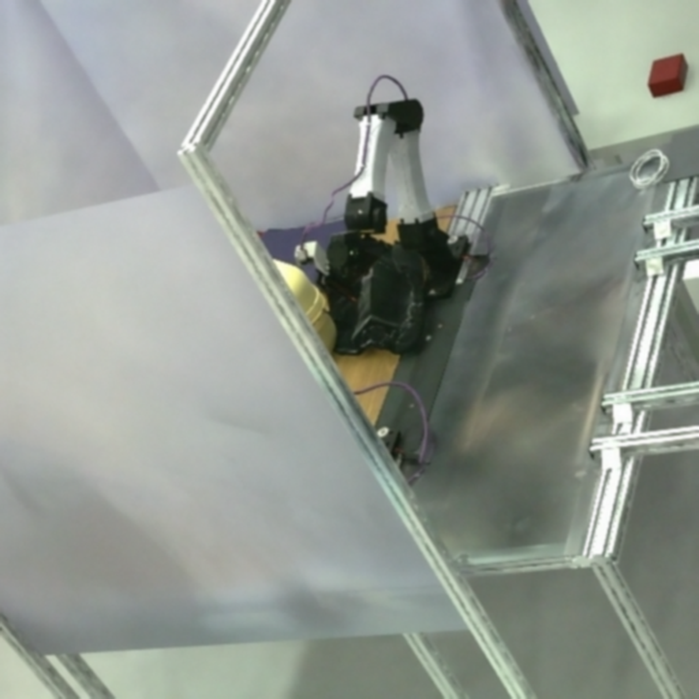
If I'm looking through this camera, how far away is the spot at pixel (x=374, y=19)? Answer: Approx. 3.8 meters
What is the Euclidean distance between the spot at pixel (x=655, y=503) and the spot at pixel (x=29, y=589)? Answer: Approx. 1.5 meters
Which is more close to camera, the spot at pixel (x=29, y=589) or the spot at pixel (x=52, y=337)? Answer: The spot at pixel (x=52, y=337)
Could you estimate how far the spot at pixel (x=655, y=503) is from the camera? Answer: Approx. 4.1 meters
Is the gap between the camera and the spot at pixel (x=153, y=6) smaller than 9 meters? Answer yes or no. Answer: Yes
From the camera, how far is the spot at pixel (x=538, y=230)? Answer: Approx. 3.8 meters
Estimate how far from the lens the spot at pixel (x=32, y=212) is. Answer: Approx. 3.9 meters
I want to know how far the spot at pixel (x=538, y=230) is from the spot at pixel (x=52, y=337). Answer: Approx. 1.3 meters
